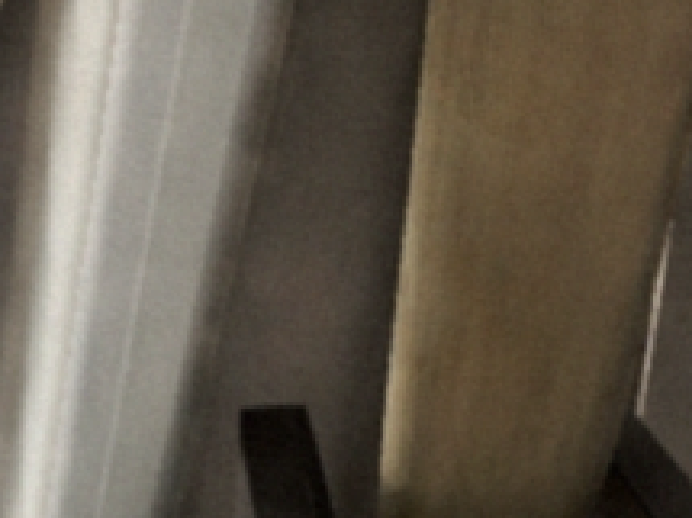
- Find the distance between point <349, 242> and the camera. Report lengths in inches. A rough figure will do. Reply in plain English.
- The camera is 7 in from point <349, 242>.
- Checking: how far is point <49, 239> from my camera right now in inches? A rough figure will do. Reply in plain English.
- 6 in or so.
- How far off is point <465, 384> from whoever took this picture in inches? A rough figure will do. Reply in plain English.
- Estimated at 6 in.
- For this image, determine the depth of point <362, 471>. Report lengths in inches. A rough figure will do. Reply in plain English.
- Point <362, 471> sits about 8 in away.
